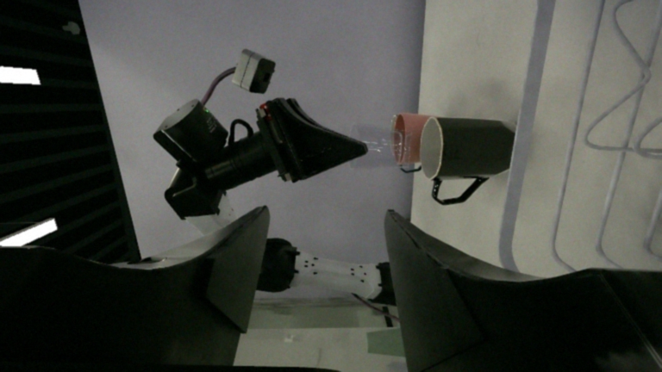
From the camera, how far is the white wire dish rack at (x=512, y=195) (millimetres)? 207 millimeters
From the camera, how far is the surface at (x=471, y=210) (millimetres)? 500 millimeters
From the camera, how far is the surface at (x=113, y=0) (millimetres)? 751 millimeters
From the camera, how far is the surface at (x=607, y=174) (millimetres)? 253 millimeters
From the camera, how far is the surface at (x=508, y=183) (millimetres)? 205 millimeters
